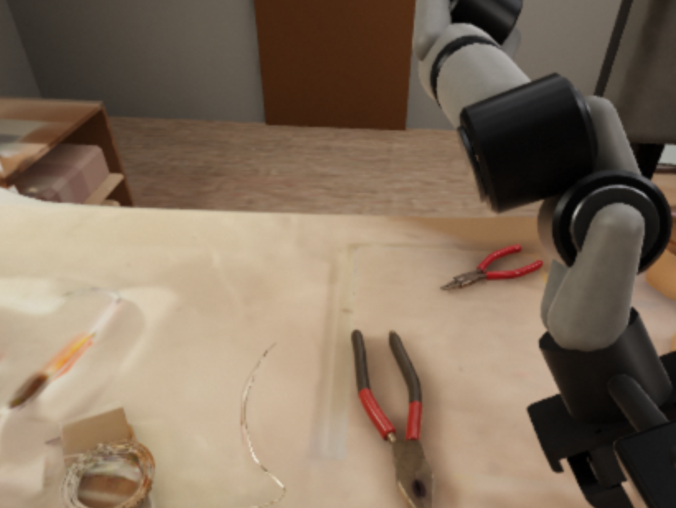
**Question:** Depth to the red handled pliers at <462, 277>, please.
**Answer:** 50.9 cm

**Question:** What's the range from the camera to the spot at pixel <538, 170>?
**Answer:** 25.7 cm

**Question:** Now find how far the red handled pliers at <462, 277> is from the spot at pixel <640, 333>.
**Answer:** 24.8 cm

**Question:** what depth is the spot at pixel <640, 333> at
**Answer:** 26.4 cm

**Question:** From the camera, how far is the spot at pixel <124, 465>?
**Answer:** 33.1 cm

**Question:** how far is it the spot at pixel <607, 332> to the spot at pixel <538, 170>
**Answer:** 9.0 cm

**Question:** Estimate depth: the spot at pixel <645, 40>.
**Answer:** 60.0 cm

